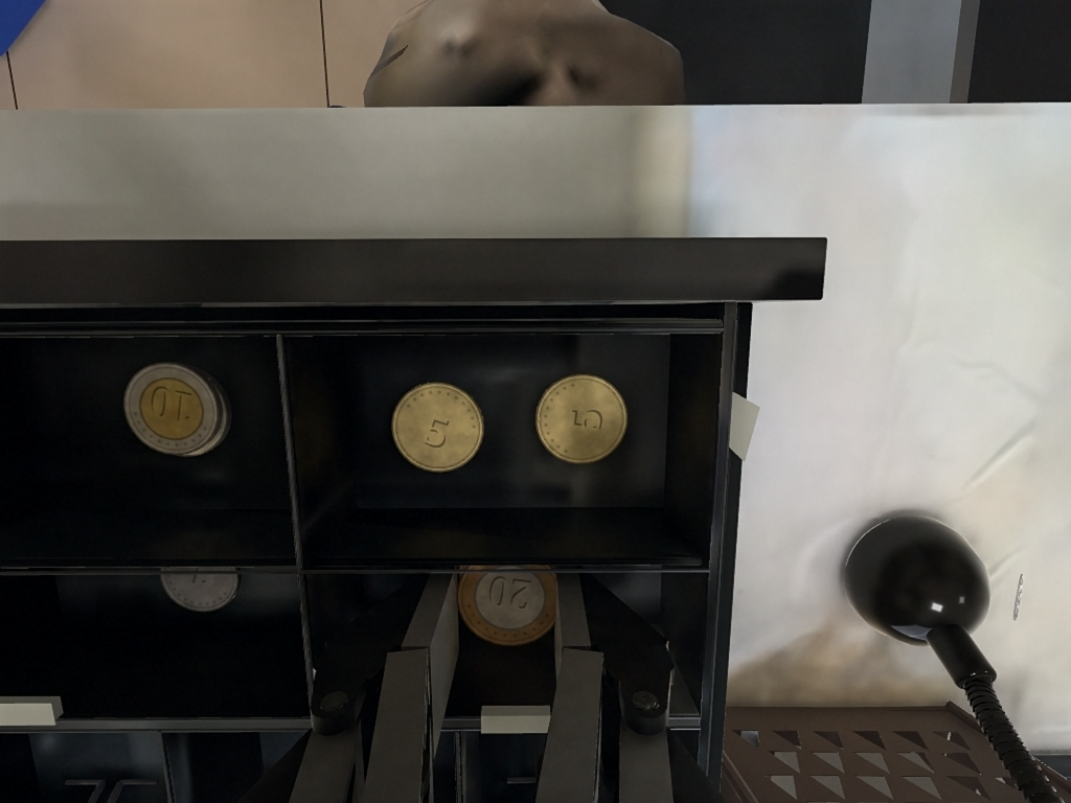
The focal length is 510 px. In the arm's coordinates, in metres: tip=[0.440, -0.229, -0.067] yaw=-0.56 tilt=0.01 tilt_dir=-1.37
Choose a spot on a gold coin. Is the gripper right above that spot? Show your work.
Gold coin: pixel (588, 403)
Where the gripper would land: (508, 582)
Error right in the image ≈ 0.024 m
Error up in the image ≈ 0.056 m
Image right, in the arm's axes = (cos(yaw), sin(yaw)) = (cos(-0.56), sin(-0.56)) = (0.847, -0.531)
Image up, in the arm's axes = (-sin(yaw), cos(yaw)) = (0.531, 0.847)
Move = error right × image right + error up × image up = 0.024 × (0.847, -0.531) + 0.056 × (0.531, 0.847) = (0.050, 0.035) m
Target = tip + move = (0.440, -0.229) + (0.050, 0.035) = (0.490, -0.194) m
Distance to move = √(0.050² + 0.035²) = 0.061 m
Lined up (within 0.02 m)? 0.061 ≥ 0.02, so no
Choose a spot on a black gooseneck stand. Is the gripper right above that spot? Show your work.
Black gooseneck stand: pixel (949, 589)
Where the gripper would land: (508, 582)
Error right in the image ≈ 0.145 m
Error up in the image ≈ -0.008 m
Image right, in the arm's axes = (cos(yaw), sin(yaw)) = (cos(-0.56), sin(-0.56)) = (0.847, -0.531)
Image up, in the arm's axes = (-sin(yaw), cos(yaw)) = (0.531, 0.847)
Move = error right × image right + error up × image up = 0.145 × (0.847, -0.531) + (-0.008) × (0.531, 0.847) = (0.119, -0.084) m
Target = tip + move = (0.440, -0.229) + (0.119, -0.084) = (0.559, -0.313) m
Distance to move = √(0.119² + (-0.084)²) = 0.146 m
Lined up (within 0.02 m)? 0.146 ≥ 0.02, so no
